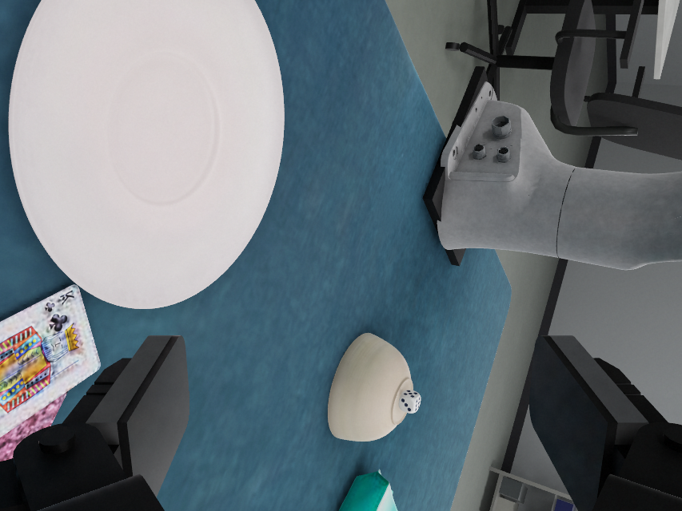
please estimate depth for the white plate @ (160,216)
0.365m
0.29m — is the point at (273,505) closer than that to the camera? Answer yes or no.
no
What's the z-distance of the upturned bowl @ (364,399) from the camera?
0.610m
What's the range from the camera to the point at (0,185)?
0.286m
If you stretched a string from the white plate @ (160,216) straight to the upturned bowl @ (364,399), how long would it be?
0.323m
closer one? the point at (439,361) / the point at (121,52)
the point at (121,52)
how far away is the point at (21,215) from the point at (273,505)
0.377m
